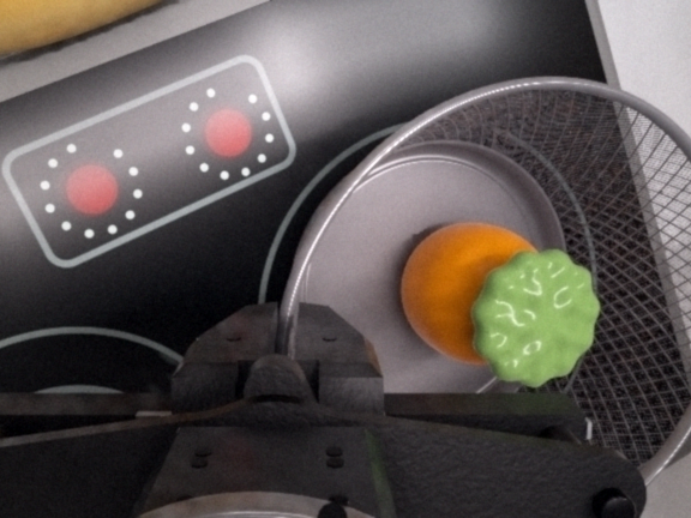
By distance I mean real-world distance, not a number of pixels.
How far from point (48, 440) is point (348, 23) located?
146 mm

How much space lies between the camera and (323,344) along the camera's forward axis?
4.72 inches

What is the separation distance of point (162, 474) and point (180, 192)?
4.77 inches

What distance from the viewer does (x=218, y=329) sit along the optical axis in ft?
0.425

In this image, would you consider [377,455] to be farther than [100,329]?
No

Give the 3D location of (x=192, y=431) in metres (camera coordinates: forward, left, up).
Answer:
(0.091, 0.020, -0.023)

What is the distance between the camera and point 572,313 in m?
0.176

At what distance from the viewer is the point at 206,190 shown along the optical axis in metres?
0.192

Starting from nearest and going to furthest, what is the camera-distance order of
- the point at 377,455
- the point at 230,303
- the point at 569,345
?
1. the point at 377,455
2. the point at 569,345
3. the point at 230,303

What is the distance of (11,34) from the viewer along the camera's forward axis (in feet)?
0.488

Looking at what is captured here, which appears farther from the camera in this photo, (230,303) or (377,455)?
(230,303)

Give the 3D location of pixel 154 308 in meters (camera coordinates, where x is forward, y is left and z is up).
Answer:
(0.192, 0.053, -0.014)

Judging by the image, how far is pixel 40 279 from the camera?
18.0cm

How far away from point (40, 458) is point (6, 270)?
3.84 inches

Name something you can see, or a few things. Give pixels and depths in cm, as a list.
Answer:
- grey mesh container (348,264): 20.7 cm
- orange green toy (457,302): 18.4 cm

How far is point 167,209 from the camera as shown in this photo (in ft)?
0.620

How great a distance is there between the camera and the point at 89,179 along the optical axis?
181 mm

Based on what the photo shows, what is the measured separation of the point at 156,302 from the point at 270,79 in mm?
70
